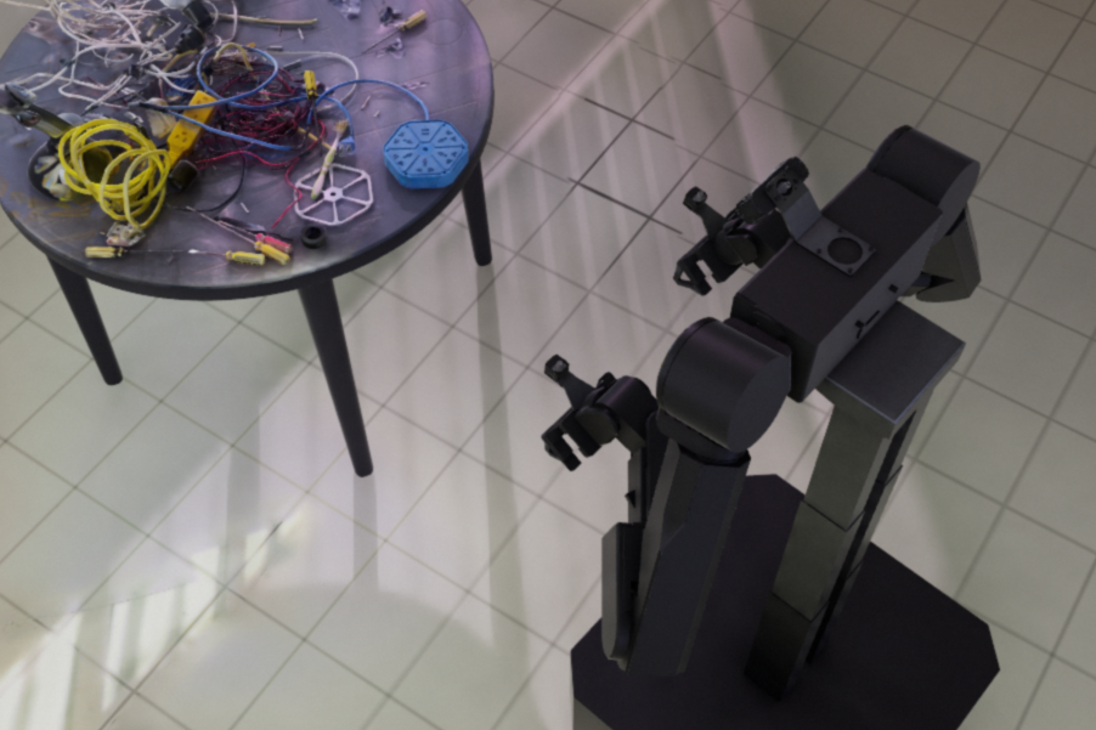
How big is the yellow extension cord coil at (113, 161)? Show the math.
True size ≈ 20.0 cm
Edge pixels: (69, 130), (165, 197)
Apparent size = sqrt((165 - 69)^2 + (197 - 130)^2) = 117 px
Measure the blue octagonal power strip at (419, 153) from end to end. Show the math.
True size ≈ 15.2 cm
Edge pixels: (382, 153), (467, 153)
Apparent size = 467 - 382 = 85 px
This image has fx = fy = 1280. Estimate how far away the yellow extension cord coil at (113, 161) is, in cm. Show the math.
Distance from the camera = focal length * true size / apparent size = 1280 * 20.0 / 117 = 218.8 cm
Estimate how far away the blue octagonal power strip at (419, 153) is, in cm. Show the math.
Distance from the camera = focal length * true size / apparent size = 1280 * 15.2 / 85 = 228.9 cm
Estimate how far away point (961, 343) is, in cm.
153.7
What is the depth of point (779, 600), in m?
1.994
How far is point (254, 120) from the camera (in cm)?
230.9
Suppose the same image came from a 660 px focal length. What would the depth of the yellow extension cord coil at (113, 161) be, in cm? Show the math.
Distance from the camera = focal length * true size / apparent size = 660 * 20.0 / 117 = 112.8 cm
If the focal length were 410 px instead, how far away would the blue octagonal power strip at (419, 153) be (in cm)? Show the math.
Distance from the camera = focal length * true size / apparent size = 410 * 15.2 / 85 = 73.3 cm
